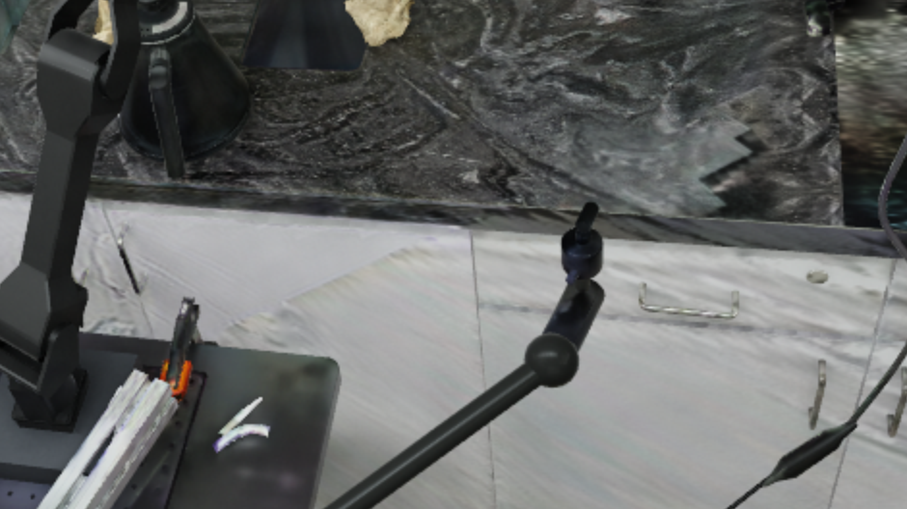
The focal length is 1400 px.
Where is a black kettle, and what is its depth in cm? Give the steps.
Location: (195, 120)
Endpoints: (123, 140), (230, 60)
Size in pixels = sqrt((230 - 123)^2 + (140 - 60)^2) = 134 px
Actual size ≈ 15.0 cm
Depth = focal length * actual size / size in pixels = 1400 * 15.0 / 134 = 156.7 cm
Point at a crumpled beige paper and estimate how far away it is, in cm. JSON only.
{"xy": [377, 14], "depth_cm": 161.6}
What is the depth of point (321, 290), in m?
1.643
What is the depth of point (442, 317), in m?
1.633
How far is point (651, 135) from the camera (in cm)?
146.5
